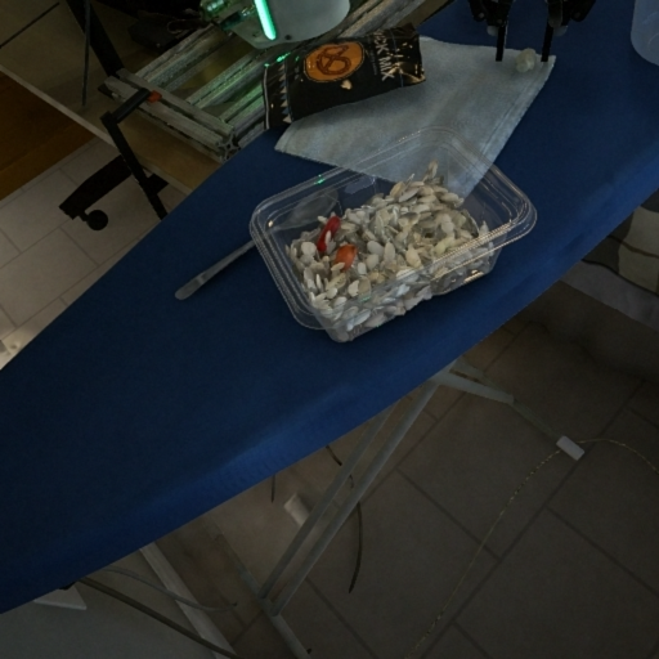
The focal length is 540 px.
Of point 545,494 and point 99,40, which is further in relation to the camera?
point 545,494

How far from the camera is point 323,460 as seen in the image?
132.1 cm

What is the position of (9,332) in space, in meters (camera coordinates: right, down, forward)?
(-1.022, 0.010, 1.713)

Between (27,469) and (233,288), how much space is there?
213 millimetres

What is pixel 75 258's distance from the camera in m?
1.84

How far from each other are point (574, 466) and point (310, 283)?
3.449ft

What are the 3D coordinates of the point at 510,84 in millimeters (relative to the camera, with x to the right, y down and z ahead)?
(188, -255, 557)

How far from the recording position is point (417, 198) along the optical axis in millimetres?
452

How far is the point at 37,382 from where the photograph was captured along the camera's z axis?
0.46 metres

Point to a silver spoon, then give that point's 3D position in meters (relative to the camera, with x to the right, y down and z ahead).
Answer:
[200,278], at (-0.116, -0.046, 0.480)

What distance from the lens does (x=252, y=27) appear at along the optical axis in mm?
779

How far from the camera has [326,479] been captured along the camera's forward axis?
1295 millimetres

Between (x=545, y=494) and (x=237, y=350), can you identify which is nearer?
(x=237, y=350)

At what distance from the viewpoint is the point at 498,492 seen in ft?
3.98

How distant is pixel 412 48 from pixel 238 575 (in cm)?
110.9

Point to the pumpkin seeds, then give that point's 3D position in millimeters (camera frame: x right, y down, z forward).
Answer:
(388, 236), at (46, -74, 425)

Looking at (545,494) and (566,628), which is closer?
(566,628)

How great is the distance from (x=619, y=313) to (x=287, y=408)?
1.05 metres

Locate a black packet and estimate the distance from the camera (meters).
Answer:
(331,70), 0.578 meters

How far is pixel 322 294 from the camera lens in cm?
39.9

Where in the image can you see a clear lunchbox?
(488, 192)
